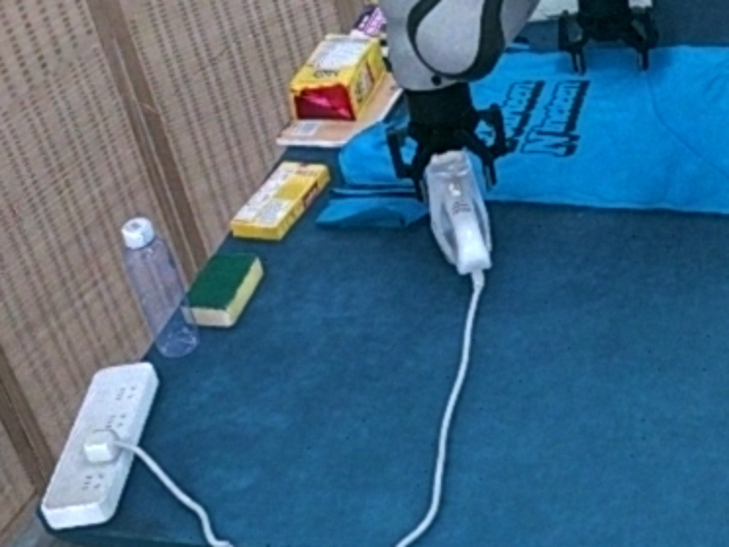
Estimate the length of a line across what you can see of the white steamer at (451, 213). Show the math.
Real size ≈ 6.7 cm
Edges: (431, 218), (484, 206)
Size in pixels = √((484 − 431)² + (218 − 206)²) = 54 px
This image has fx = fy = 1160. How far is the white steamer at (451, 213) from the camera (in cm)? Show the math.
Distance = focal length × real size / size in pixels = 1160 × 6.7 / 54 = 143.9 cm
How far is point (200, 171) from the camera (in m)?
2.504
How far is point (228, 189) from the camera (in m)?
2.552
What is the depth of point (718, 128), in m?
1.566
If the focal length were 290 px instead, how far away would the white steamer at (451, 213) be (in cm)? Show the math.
Distance = focal length × real size / size in pixels = 290 × 6.7 / 54 = 36.0 cm
